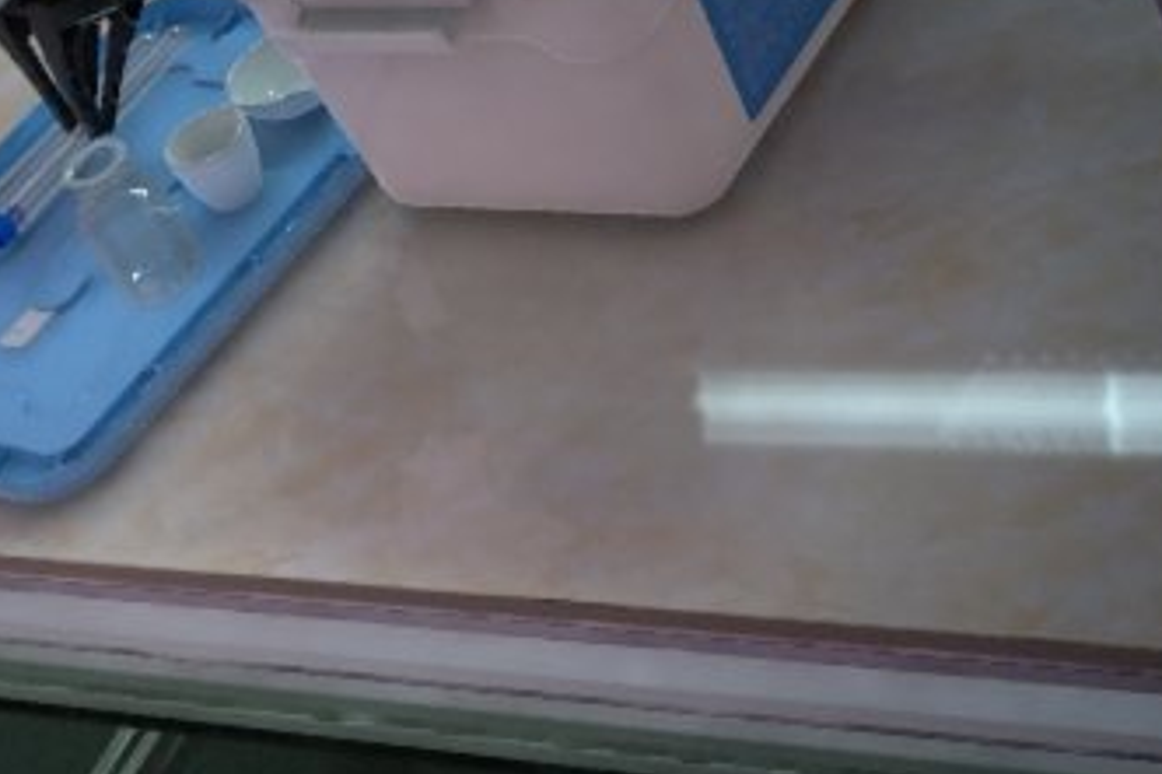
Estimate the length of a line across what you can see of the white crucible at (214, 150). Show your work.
Actual size ≈ 5.2 cm
Endpoints: (185, 121), (256, 192)
Size in pixels = sqrt((256 - 185)^2 + (192 - 121)^2) = 100 px
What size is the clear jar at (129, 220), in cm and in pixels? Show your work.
Actual size ≈ 8.6 cm
Endpoints: (84, 148), (180, 300)
Size in pixels = sqrt((180 - 84)^2 + (300 - 148)^2) = 180 px
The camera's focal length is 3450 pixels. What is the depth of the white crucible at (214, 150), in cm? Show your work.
Distance from the camera = focal length * actual size / size in pixels = 3450 * 5.2 / 100 = 179.4 cm
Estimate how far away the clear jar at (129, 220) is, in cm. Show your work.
Distance from the camera = focal length * actual size / size in pixels = 3450 * 8.6 / 180 = 164.8 cm
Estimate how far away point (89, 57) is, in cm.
177.1
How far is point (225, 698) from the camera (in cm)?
148.8
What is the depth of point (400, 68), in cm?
153.0
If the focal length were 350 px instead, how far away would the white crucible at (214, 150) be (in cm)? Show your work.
Distance from the camera = focal length * actual size / size in pixels = 350 * 5.2 / 100 = 18.2 cm
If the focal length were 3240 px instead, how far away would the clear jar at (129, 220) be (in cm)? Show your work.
Distance from the camera = focal length * actual size / size in pixels = 3240 * 8.6 / 180 = 154.8 cm
